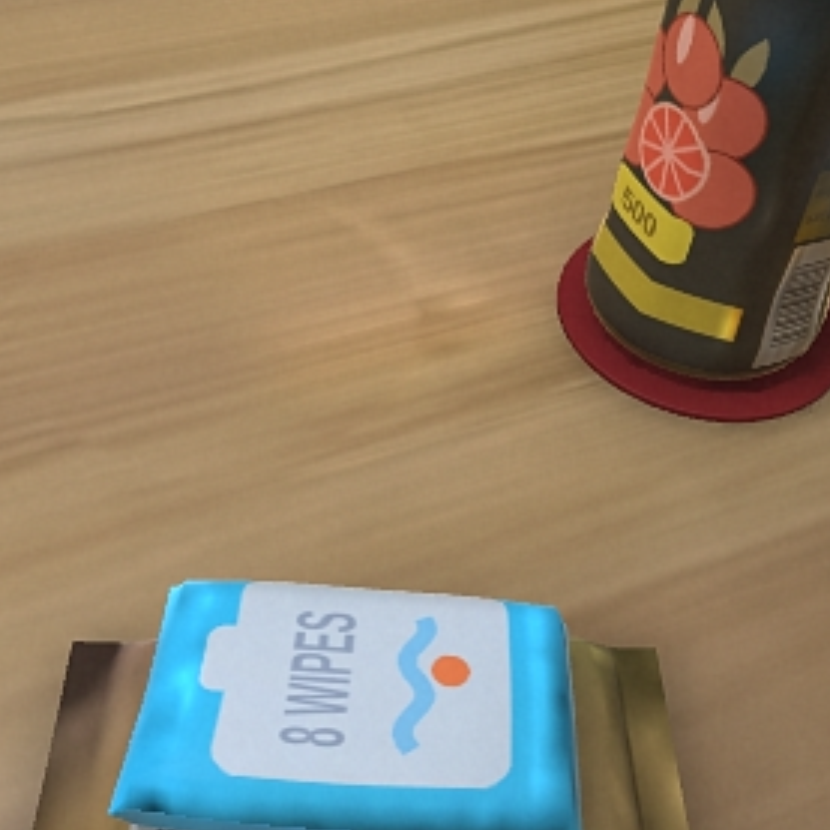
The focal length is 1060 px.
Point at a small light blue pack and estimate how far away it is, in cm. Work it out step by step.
Location: (468, 738)
Opposite edges: (143, 702), (574, 735)
Apparent size = √((574 − 143)² + (735 − 702)²) = 432 px
True size ≈ 7.7 cm
Depth = focal length × true size ÷ apparent size = 1060 × 7.7 ÷ 432 = 18.9 cm
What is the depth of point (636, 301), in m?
0.30
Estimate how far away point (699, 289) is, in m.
0.29
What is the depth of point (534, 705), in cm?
19.0
